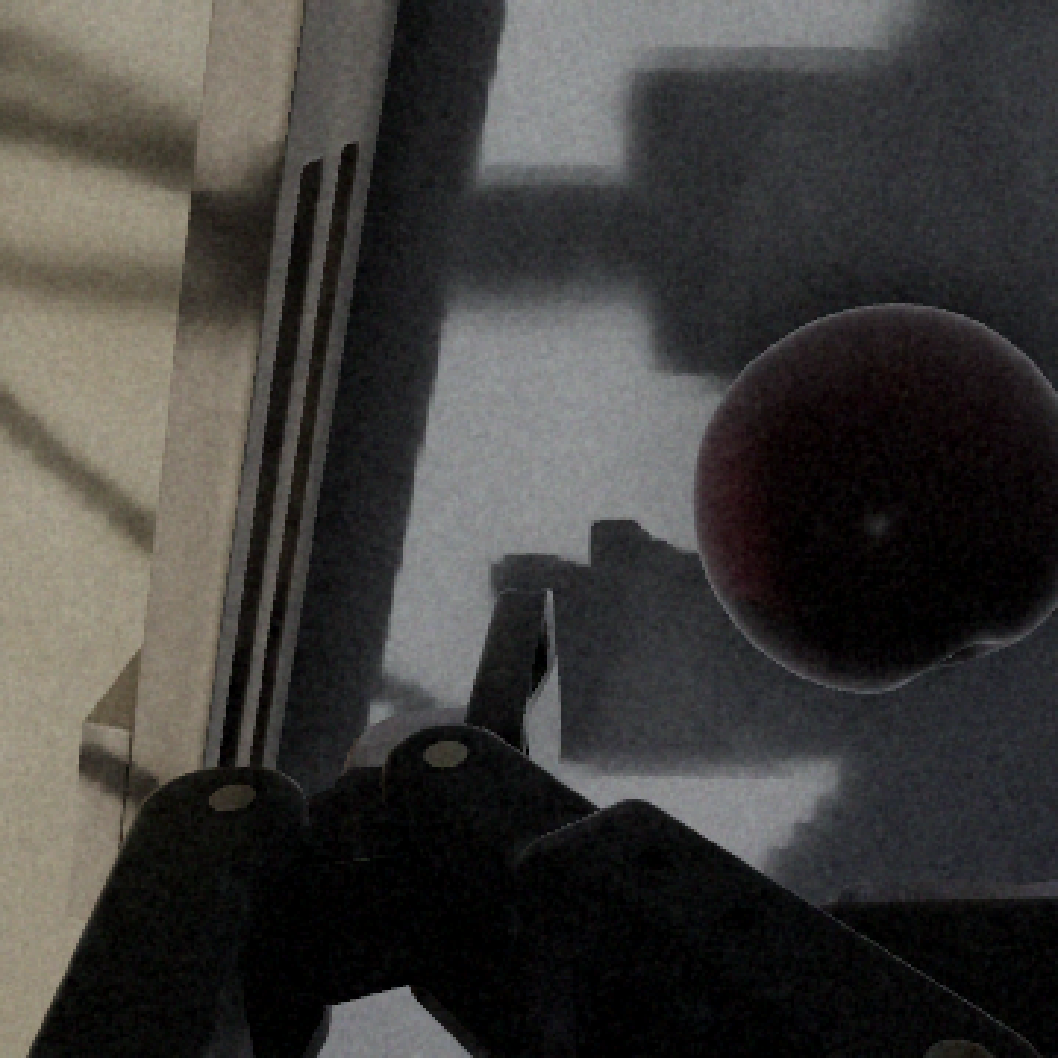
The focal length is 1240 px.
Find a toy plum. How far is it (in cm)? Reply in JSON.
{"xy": [936, 542], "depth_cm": 14.8}
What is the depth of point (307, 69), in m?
0.125
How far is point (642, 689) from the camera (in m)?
0.210
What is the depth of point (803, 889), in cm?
22.7
